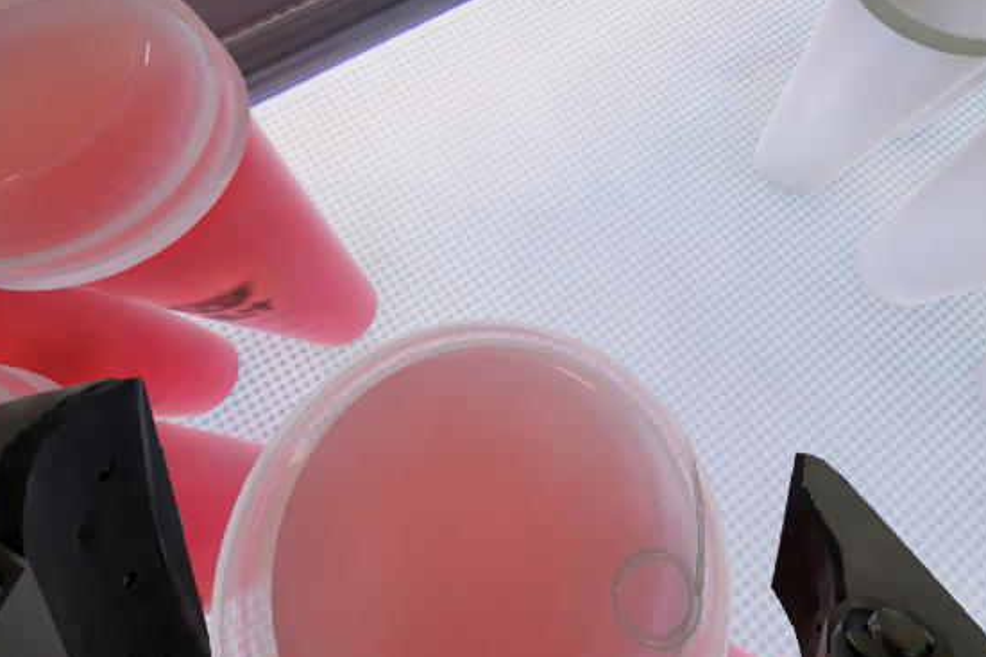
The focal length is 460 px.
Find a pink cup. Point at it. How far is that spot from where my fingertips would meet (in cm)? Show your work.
Where the fingertips would meet: at (497, 448), depth ≈ 10.2 cm
Pink cup: at (421, 555), depth ≈ 7.4 cm
Forward = object depth − fingertip depth = 7.4 − 10.2 = -2.8 cm
Right of the fingertips ≈ -0.9 cm
Down from the fingertips ≈ 1.0 cm
Distance = √(forward² + right² + down²) = √((-2.8)² + (-0.9)² + 1.0²) = 3.1 cm
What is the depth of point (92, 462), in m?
0.06
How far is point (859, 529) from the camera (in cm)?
6.5
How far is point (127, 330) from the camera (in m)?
0.20
